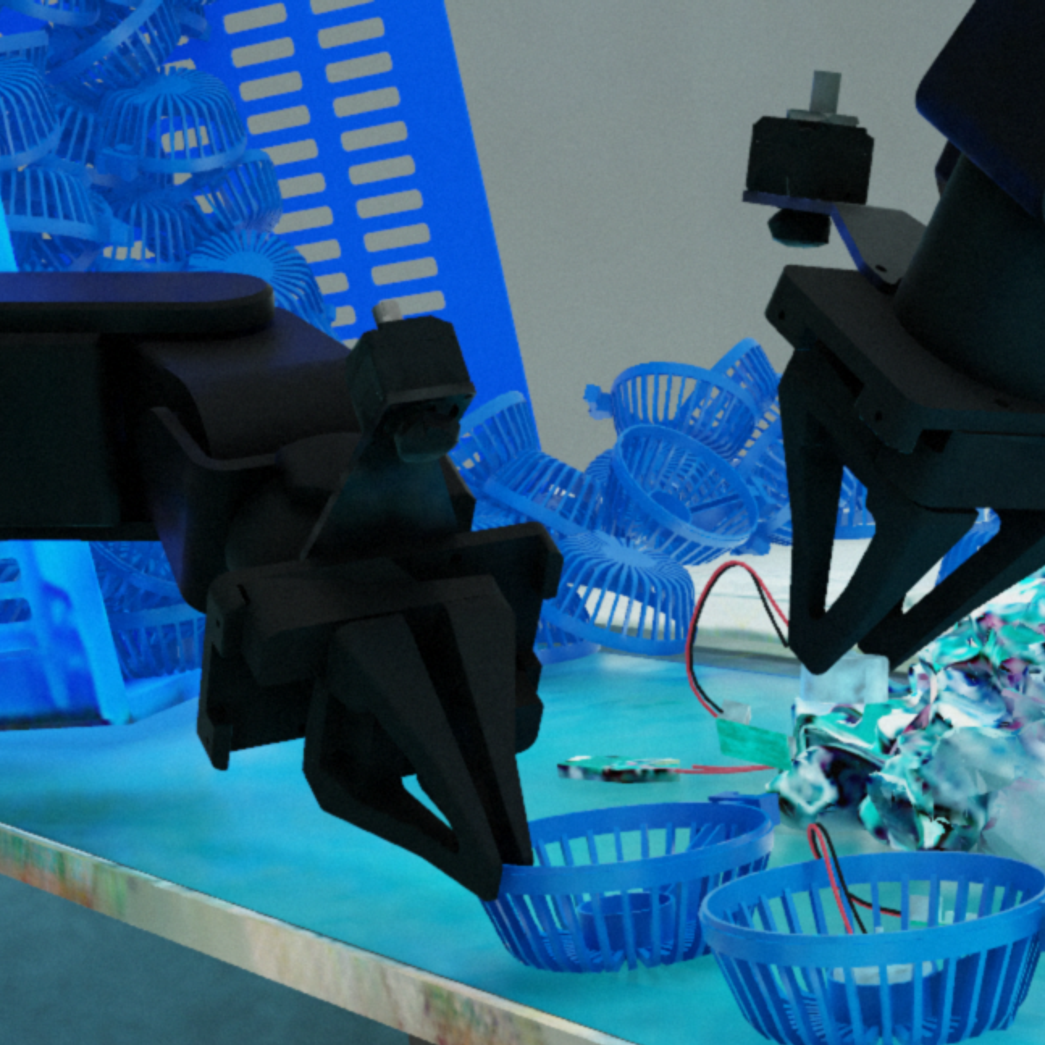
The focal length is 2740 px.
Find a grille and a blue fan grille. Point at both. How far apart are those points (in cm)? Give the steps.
Grille: pixel (637, 517), depth ≈ 143.5 cm
Blue fan grille: pixel (629, 935), depth ≈ 72.5 cm
Gap across the image ≈ 19.1 cm
Depth gap = 143.5 - 72.5 = 71.0 cm
Distance = sqrt(gap across the image^2 + depth gap^2) = sqrt(19.1^2 + 71.0^2) = 73.5 cm
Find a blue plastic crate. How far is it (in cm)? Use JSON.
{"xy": [491, 351], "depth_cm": 154.7}
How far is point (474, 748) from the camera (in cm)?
77.9
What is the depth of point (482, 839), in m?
0.725
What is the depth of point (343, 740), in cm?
76.6
